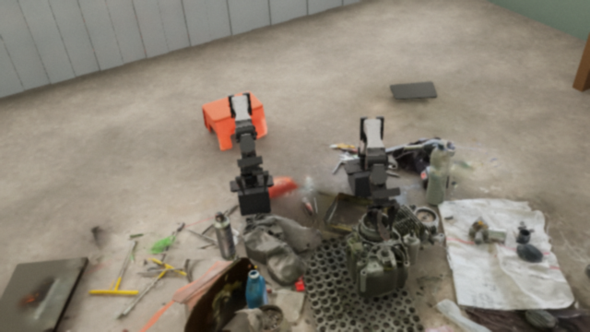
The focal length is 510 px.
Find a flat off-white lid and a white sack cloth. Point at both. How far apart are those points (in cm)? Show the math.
Flat off-white lid: pixel (291, 313), depth ≈ 194.6 cm
White sack cloth: pixel (491, 268), depth ≈ 204.7 cm
Offset in the image plane ≈ 80.9 cm
Depth offset = 204.7 − 194.6 = 10.1 cm
Total distance = √(offset in the image plane² + depth offset²) = √(80.9² + 10.1²) = 81.5 cm
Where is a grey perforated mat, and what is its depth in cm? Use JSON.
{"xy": [327, 266], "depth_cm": 211.2}
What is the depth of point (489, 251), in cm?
212.8
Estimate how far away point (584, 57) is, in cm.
295.9
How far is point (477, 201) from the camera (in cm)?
235.7
